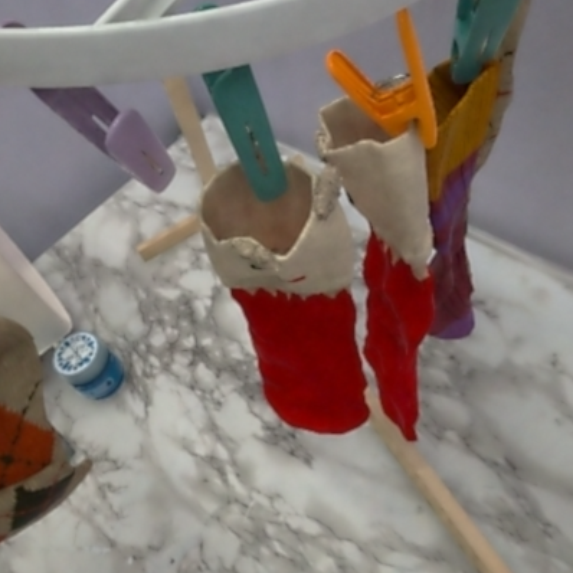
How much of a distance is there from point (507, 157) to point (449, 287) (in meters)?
0.267

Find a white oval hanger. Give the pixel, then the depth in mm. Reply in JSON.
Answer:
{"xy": [64, 66], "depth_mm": 136}

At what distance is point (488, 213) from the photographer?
60.4 centimetres

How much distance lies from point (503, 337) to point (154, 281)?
1.427ft

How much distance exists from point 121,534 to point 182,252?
384mm

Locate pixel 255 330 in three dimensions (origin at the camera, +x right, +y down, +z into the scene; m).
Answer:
(-0.022, 0.029, 0.310)

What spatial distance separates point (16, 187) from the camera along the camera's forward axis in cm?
71.8

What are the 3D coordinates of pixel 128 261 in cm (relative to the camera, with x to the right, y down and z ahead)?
(-24.0, -3.6, 70.3)

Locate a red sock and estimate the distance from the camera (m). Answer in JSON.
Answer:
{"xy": [317, 314], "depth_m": 0.283}

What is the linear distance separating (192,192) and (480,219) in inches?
16.05

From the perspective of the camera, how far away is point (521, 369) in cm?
51.9

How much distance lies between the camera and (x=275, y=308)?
0.924 feet

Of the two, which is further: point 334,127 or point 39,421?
point 334,127

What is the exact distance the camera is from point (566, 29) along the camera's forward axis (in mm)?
423

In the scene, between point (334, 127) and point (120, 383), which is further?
point (120, 383)

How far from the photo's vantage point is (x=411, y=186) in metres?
0.216

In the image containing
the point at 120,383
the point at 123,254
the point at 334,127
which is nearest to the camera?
the point at 334,127

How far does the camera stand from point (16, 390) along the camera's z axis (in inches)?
5.82

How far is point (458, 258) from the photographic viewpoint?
0.394m
